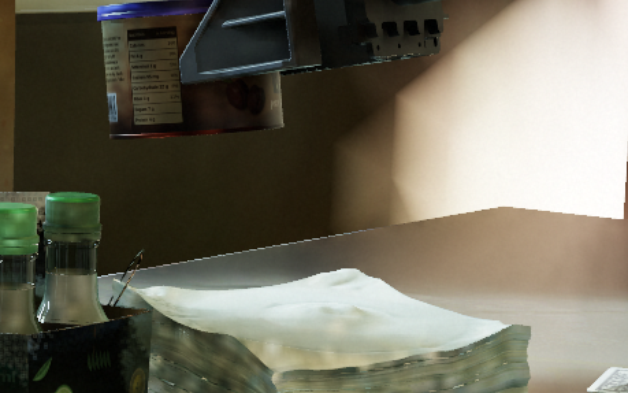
From the look of it, the surface at (64, 10) is 254 centimetres from the camera.
From the look of it, the surface at (345, 65) is 108 centimetres from the camera.
From the look of it, the surface at (513, 248) is 211 centimetres from the camera.
From the look of it, the surface at (372, 237) is 215 centimetres from the camera.
From the look of it, the surface at (360, 284) is 130 centimetres from the camera.
From the look of it, the surface at (363, 359) is 113 centimetres from the camera.
The camera depth at the surface at (203, 58) is 103 centimetres.
The actual distance between the surface at (372, 237) and the surface at (345, 65) is close to 107 centimetres.
